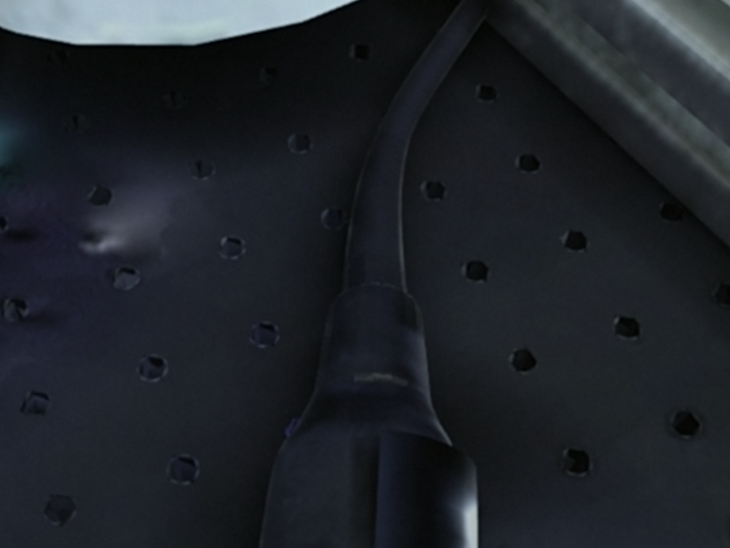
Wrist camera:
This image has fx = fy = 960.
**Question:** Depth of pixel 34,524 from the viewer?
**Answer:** Approx. 183 millimetres.

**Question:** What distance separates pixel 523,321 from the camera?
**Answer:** Approx. 214 millimetres.

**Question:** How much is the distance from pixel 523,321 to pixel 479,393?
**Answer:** Approx. 21 millimetres.

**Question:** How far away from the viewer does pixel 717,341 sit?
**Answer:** Approx. 212 millimetres.

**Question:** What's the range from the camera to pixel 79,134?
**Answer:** Approx. 244 millimetres.

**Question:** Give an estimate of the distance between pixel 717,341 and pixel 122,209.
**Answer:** Approx. 140 millimetres.

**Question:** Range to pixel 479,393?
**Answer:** Approx. 203 millimetres.

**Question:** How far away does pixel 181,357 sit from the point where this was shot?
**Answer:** Approx. 207 millimetres.

